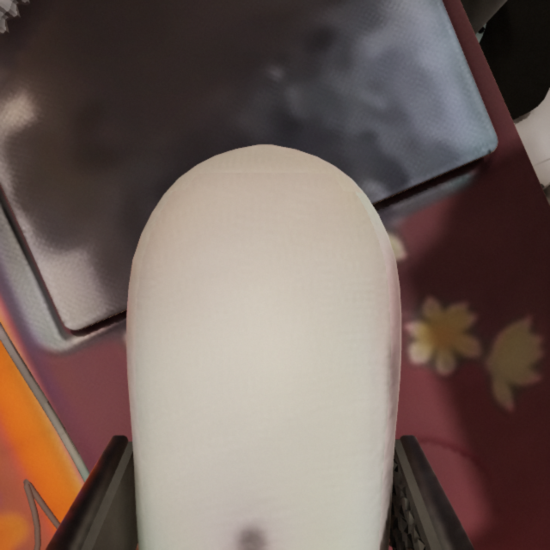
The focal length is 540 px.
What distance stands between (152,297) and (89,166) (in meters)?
0.110

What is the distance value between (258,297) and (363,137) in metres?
0.115

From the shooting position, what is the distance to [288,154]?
12.4 cm

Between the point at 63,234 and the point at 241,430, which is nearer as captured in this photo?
the point at 241,430

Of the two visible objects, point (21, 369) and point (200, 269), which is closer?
point (200, 269)

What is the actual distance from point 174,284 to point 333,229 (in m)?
0.034

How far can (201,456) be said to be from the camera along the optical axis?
10.7cm

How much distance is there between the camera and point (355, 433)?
4.27 inches

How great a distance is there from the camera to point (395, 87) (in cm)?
19.8

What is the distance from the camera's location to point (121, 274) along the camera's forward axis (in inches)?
7.95

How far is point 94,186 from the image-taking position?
0.200 meters

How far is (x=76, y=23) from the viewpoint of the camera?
0.197 meters

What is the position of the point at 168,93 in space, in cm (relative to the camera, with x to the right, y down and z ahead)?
(-3.9, -6.7, 19.9)

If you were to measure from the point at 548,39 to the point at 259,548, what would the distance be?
1.012 metres

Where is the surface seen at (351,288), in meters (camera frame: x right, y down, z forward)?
(0.015, 0.003, 0.108)

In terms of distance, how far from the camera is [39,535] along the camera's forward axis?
0.694ft

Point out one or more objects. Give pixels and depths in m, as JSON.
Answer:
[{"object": "white mouse", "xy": [292, 391], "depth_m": 0.105}, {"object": "thin cable", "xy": [64, 433], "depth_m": 0.213}]
